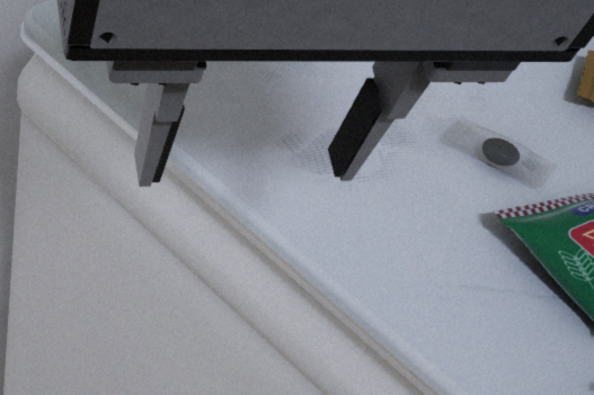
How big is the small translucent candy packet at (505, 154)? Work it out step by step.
Physical span ≈ 5.7 cm
Endpoints: (452, 127), (549, 176)
Span in the image = √((549 - 452)² + (176 - 127)²) = 109 px
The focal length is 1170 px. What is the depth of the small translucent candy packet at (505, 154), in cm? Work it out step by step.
Depth = focal length × physical span / span in the image = 1170 × 5.7 / 109 = 61.2 cm
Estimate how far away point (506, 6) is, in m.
0.321
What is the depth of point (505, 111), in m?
0.661
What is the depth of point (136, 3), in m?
0.293
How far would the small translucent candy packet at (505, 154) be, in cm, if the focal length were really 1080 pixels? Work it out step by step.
Depth = focal length × physical span / span in the image = 1080 × 5.7 / 109 = 56.5 cm
